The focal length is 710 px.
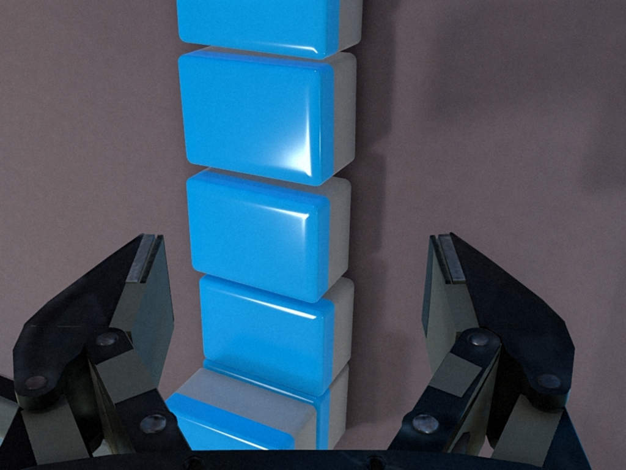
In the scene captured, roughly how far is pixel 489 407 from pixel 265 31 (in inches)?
4.83

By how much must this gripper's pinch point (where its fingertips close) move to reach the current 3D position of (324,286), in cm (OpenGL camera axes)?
(0.8, -0.8, -5.6)

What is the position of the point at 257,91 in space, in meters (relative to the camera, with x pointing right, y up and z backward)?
(-0.017, 0.043, -0.216)

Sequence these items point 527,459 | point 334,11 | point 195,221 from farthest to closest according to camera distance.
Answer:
point 195,221
point 334,11
point 527,459

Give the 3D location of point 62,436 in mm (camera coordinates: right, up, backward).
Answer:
(-44, -35, -125)

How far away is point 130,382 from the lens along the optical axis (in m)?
0.130

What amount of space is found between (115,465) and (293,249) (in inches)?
5.56

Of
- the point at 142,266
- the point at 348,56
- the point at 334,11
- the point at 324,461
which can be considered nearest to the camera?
the point at 324,461

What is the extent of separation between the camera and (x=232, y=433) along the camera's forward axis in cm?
24.4

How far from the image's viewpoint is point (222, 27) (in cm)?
21.3

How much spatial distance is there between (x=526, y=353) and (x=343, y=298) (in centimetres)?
12.1

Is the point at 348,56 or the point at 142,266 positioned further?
the point at 348,56

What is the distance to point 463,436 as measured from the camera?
129 millimetres

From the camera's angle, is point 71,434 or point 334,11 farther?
point 334,11

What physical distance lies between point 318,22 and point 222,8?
0.103 feet

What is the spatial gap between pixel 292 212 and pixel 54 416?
11.4 cm

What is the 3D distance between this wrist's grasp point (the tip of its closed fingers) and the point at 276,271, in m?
0.056

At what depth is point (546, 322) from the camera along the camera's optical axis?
0.144m

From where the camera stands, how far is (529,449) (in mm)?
122

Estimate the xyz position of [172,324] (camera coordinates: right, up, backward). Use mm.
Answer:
(-36, -23, -184)

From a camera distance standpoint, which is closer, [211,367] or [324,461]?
[324,461]

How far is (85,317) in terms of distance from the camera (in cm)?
14.6

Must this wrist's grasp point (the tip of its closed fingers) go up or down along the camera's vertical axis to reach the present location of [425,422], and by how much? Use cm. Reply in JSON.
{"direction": "down", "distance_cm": 2.2}

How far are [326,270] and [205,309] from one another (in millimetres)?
53

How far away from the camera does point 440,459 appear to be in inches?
3.82

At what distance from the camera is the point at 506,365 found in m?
0.138

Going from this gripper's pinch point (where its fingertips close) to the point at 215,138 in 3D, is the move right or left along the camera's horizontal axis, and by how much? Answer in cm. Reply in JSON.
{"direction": "left", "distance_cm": 2.8}
